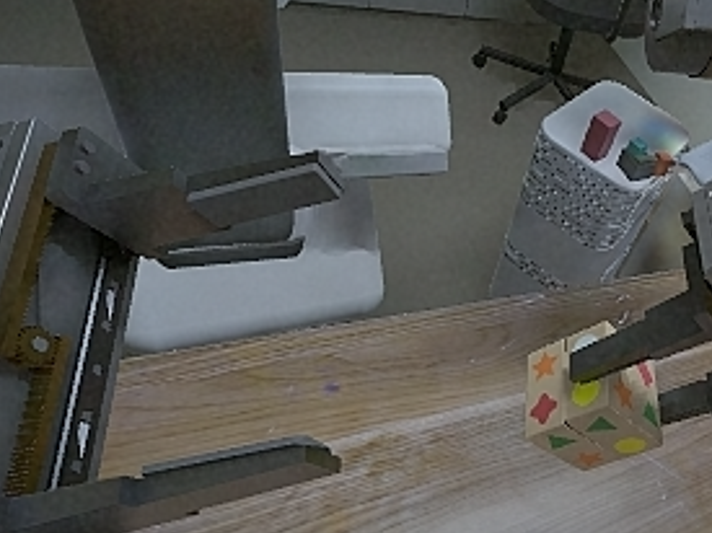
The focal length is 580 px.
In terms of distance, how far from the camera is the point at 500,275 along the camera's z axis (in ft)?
5.07

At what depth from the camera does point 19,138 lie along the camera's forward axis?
0.763ft

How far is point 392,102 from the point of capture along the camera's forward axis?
0.76 m

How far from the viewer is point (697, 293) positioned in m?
0.18

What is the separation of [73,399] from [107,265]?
0.05m

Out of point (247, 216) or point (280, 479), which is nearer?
point (280, 479)

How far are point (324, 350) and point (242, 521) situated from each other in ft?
0.48

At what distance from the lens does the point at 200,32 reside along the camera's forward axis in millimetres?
588

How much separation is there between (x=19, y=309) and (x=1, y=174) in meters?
0.05

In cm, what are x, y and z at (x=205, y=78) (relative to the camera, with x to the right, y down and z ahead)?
(-10.2, -15.7, 62.0)

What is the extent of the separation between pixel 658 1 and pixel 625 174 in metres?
0.85

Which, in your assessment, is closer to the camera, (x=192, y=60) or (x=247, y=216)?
(x=247, y=216)

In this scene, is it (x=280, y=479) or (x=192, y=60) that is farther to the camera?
(x=192, y=60)

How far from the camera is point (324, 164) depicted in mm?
195

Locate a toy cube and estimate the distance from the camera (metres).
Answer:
(557, 420), 0.244 metres

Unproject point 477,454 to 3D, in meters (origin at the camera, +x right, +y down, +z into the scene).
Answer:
(0.104, 0.156, 0.454)

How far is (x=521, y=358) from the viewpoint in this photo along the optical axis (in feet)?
1.69

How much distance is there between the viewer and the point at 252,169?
0.20 m
